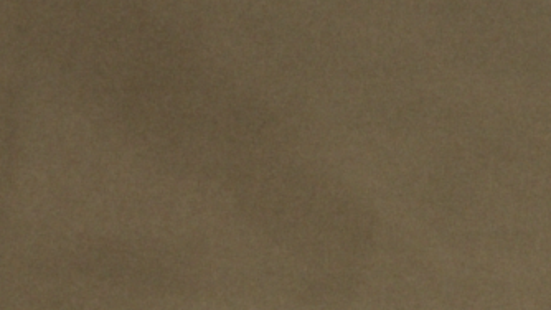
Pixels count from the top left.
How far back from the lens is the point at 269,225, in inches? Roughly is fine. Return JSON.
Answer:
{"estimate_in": 6}
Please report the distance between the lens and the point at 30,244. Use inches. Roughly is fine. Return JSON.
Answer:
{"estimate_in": 6}
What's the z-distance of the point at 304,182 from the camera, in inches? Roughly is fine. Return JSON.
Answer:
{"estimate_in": 5}
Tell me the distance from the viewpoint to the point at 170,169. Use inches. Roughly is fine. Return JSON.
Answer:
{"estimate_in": 6}
